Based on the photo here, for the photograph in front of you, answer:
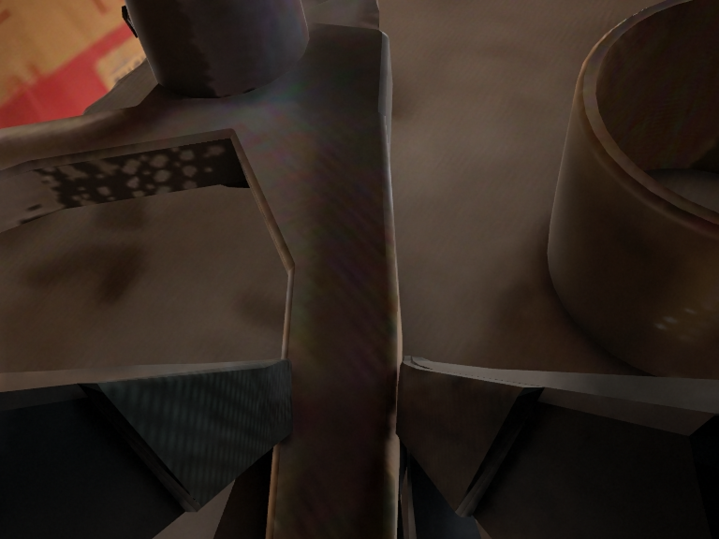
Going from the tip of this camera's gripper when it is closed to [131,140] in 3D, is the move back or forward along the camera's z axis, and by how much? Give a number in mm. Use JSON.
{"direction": "forward", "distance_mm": 22}

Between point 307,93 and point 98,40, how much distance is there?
617mm

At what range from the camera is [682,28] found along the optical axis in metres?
0.110

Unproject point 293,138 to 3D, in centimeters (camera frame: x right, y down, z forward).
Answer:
(-1.1, -2.3, 10.1)

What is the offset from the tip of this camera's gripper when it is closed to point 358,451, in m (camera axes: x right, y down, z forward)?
(0.002, 0.002, -0.016)

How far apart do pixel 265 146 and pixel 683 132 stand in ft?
0.310

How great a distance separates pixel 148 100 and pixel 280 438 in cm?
7.7

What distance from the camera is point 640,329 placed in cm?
10.5

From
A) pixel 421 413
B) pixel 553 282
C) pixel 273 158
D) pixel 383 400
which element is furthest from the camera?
pixel 553 282

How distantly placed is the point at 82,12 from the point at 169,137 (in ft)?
1.960

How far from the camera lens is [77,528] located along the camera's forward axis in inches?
1.01

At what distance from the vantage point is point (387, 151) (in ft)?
0.323

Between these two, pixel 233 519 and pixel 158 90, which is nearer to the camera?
pixel 233 519

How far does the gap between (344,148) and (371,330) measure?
3.6cm

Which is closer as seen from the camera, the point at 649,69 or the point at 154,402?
the point at 154,402

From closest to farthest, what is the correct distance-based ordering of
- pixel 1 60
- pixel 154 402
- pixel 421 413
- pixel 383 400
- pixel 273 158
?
pixel 154 402 < pixel 421 413 < pixel 383 400 < pixel 273 158 < pixel 1 60

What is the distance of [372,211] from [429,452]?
0.048 m

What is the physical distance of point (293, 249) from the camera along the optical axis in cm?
8.7

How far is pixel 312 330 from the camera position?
0.078 m

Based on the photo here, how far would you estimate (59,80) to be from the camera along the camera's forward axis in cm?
61.7

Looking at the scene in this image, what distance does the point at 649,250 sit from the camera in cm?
9.0

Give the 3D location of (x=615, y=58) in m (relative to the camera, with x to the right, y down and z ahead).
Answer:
(0.047, -0.038, 0.107)

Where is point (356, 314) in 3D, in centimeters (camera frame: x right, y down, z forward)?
(0.0, 0.6, 7.9)

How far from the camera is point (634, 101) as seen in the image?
122 mm

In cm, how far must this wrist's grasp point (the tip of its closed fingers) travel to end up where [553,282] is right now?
6.4

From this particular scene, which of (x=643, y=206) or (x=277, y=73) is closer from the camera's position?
(x=643, y=206)

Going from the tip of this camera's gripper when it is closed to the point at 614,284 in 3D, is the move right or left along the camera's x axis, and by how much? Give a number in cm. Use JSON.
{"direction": "right", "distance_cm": 4.6}
